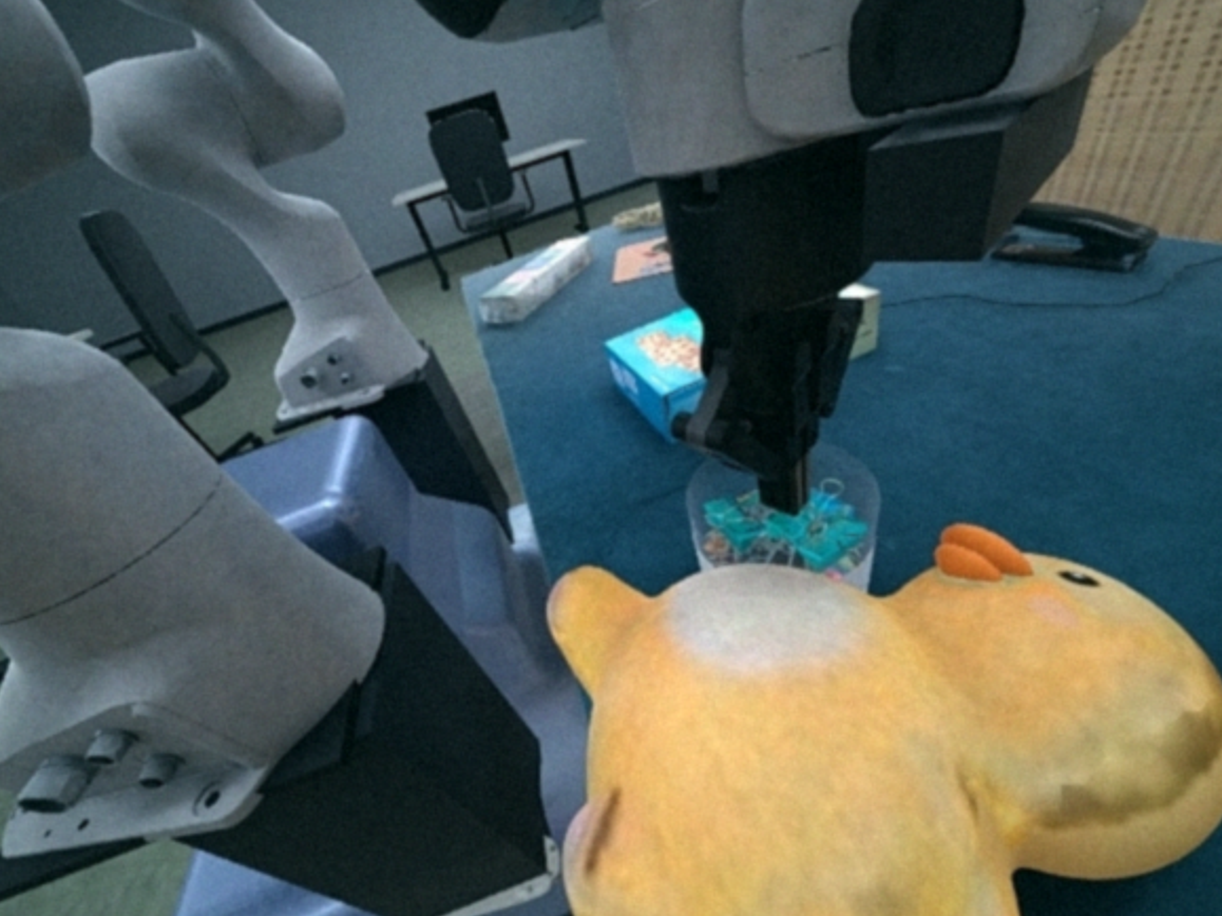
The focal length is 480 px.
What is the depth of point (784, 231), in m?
0.147
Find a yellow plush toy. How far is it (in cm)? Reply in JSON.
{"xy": [803, 809], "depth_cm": 11.5}
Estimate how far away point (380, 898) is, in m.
0.409
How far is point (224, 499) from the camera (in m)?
0.255
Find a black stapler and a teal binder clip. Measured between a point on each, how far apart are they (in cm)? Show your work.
Black stapler: at (1130, 237), depth ≈ 43.7 cm
Teal binder clip: at (729, 518), depth ≈ 26.8 cm
Gap across the image ≈ 47.1 cm
Depth gap = 43.7 − 26.8 = 16.9 cm
Total distance = √(gap across the image² + depth gap²) = √(47.1² + 16.9²) = 50.0 cm
